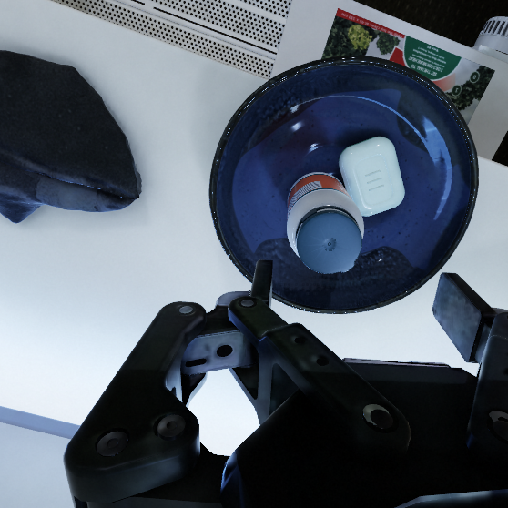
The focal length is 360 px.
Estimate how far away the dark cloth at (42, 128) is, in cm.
29.3
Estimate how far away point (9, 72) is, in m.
0.263
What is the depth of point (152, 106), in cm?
29.6
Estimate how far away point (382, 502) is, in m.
0.061
